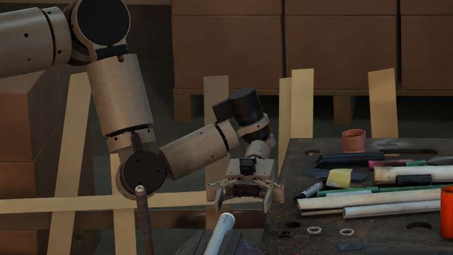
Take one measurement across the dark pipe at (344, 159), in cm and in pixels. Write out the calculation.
Actual span ≈ 14.5 cm
Edge pixels: (315, 161), (384, 157)
Span in the image = √((384 - 315)² + (161 - 157)²) = 69 px
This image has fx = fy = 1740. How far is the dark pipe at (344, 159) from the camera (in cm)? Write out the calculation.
Distance from the camera = focal length × actual span / span in the image = 1740 × 14.5 / 69 = 365.7 cm
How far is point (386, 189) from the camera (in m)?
3.470
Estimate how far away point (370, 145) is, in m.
3.760
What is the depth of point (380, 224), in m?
3.354
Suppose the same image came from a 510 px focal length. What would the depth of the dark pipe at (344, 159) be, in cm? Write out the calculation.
Distance from the camera = focal length × actual span / span in the image = 510 × 14.5 / 69 = 107.2 cm
